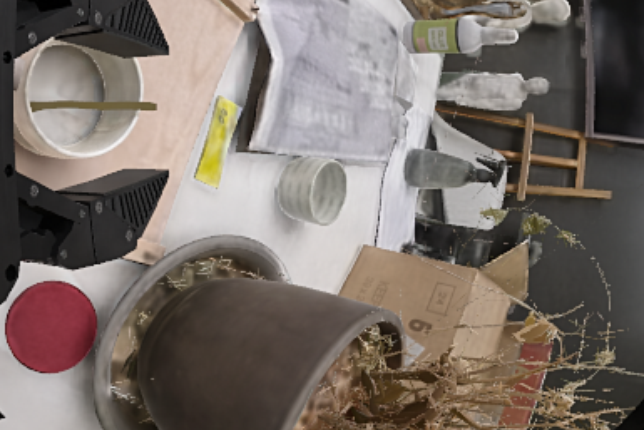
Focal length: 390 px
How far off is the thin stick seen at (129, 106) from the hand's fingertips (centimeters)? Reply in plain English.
5.1 centimeters, roughly.
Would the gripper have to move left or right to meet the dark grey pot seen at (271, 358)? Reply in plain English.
Confirmed: right.
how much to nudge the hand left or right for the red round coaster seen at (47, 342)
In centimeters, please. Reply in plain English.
Close to 13.7 centimeters left.
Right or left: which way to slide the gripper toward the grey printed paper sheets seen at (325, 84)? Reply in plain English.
It's right for the grey printed paper sheets seen at (325, 84).
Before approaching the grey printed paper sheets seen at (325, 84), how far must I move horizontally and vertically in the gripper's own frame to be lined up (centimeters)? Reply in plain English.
The alignment correction needed for the grey printed paper sheets seen at (325, 84) in the tool frame is 9.5 centimeters right and 3.9 centimeters up.
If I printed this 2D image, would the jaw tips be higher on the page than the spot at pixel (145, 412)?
Yes.
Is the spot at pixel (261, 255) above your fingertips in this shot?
No.
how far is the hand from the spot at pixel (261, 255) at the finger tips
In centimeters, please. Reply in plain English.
It's 25.4 centimeters.
